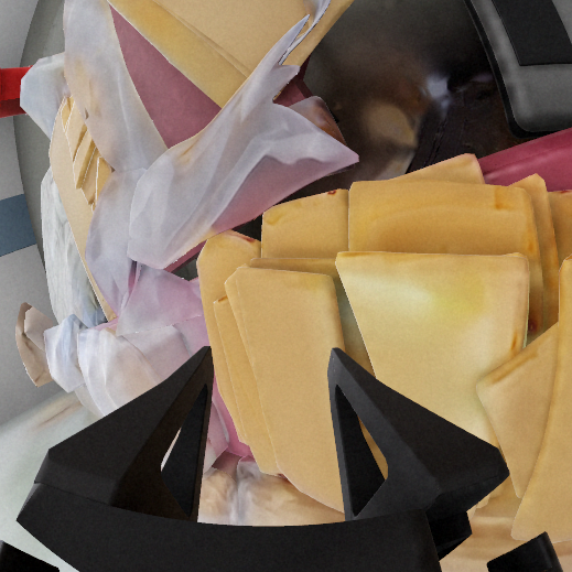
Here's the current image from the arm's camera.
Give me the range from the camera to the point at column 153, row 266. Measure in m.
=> around 0.376 metres
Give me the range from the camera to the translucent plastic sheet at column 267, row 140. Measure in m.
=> around 0.268 metres
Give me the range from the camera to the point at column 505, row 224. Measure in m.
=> around 0.158 metres
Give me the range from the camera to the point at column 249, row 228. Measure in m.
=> around 1.173 metres
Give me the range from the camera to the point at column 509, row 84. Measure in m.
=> around 0.405 metres
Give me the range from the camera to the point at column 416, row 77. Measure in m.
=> around 0.641 metres
